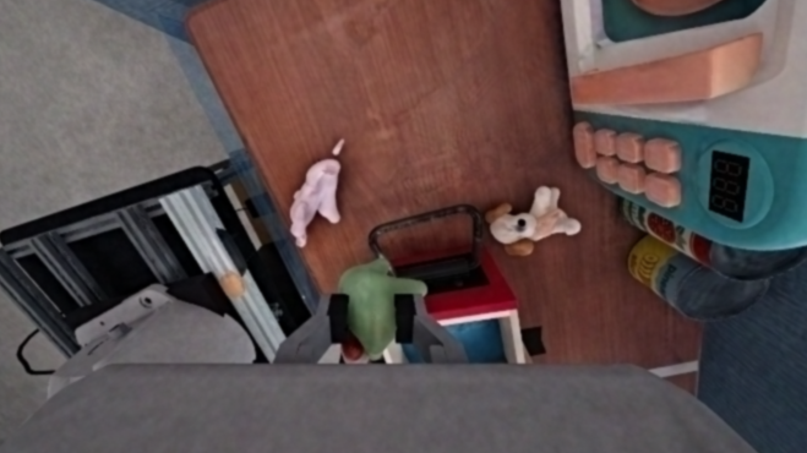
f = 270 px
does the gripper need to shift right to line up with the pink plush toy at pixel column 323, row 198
No.

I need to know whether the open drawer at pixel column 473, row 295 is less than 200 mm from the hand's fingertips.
Yes.

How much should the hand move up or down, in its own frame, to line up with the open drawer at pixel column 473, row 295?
Down 44 mm.

